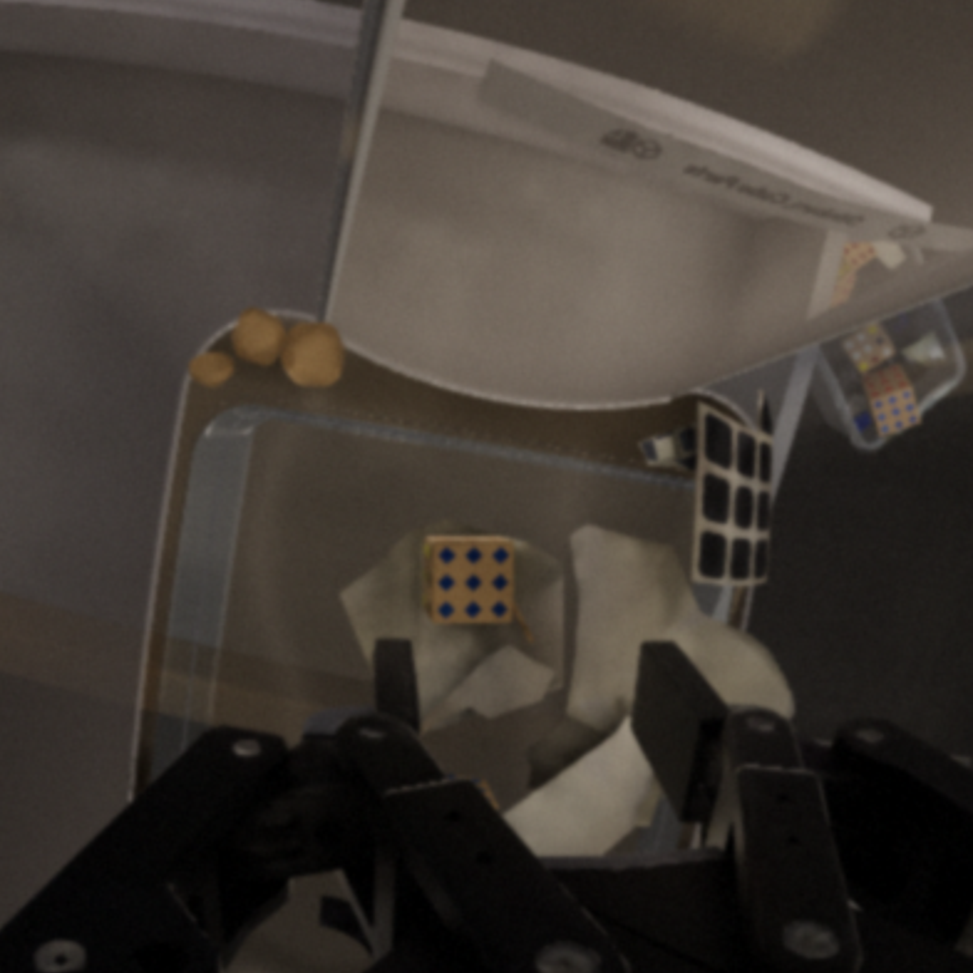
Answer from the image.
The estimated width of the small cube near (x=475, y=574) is 3.1cm.
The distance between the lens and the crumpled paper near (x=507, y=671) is 30.8cm.
